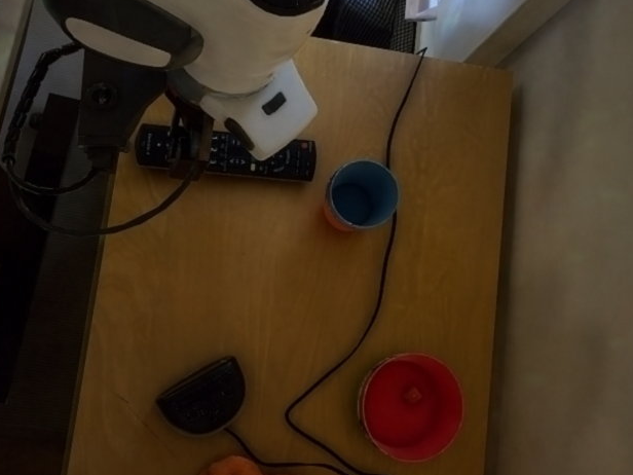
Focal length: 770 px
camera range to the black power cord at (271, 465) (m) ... 0.853
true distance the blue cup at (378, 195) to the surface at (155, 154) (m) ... 0.264
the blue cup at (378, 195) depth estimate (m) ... 0.907
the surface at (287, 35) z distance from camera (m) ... 0.472
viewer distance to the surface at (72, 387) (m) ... 1.579
